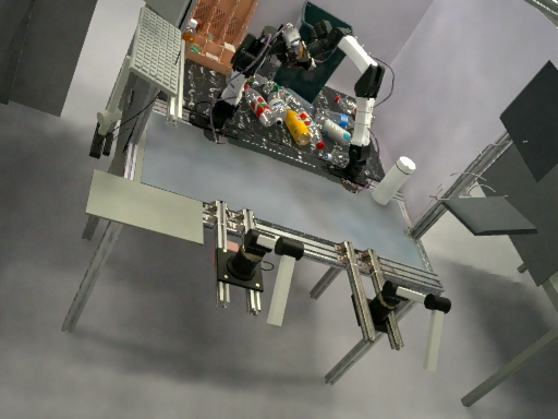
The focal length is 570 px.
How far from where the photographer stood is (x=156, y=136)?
6.397ft

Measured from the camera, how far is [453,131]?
234.4 cm

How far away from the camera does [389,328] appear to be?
1.835 m

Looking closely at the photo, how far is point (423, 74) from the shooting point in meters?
2.664

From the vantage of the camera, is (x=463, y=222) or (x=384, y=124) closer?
(x=463, y=222)

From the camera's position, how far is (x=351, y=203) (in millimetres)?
2267

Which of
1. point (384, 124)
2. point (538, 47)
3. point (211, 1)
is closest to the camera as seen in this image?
point (538, 47)

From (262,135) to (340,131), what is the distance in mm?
431

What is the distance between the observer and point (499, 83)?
7.048 ft

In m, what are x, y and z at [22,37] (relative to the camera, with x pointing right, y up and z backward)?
(-1.188, 0.795, -2.620)

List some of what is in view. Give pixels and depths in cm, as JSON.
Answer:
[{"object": "white vacuum flask", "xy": [380, 196], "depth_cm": 234.8}, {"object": "yellow plastic bottle", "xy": [300, 127], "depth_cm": 238.3}]

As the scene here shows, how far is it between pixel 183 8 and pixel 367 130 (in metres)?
1.075

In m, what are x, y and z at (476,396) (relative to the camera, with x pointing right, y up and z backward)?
(0.997, -0.942, -2.853)

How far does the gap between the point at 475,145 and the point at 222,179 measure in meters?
0.993

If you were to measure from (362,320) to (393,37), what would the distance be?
5.471 ft

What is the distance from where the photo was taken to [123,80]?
1465 mm

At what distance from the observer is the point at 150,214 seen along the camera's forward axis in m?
1.668

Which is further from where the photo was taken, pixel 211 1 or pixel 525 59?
pixel 211 1
